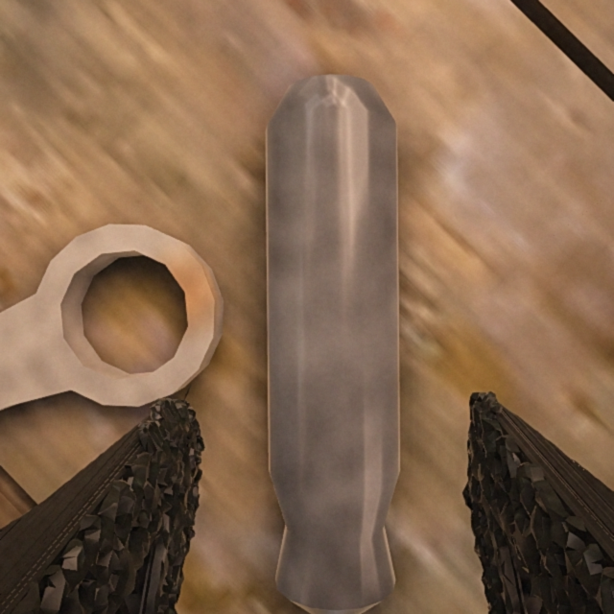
Checking alignment with pixel (269, 404): does the arm go left or right? Answer: Left
Does the TCP fall short of the combination wrench after 2 inches along its heading? (Y/N) Answer: N
What's the sideways correction so the jaws line up with the combination wrench? Answer: Left: 2 inches
Is pixel (175, 364) within a radius of 2 inches around the gripper fingertips? (Y/N) Answer: Y
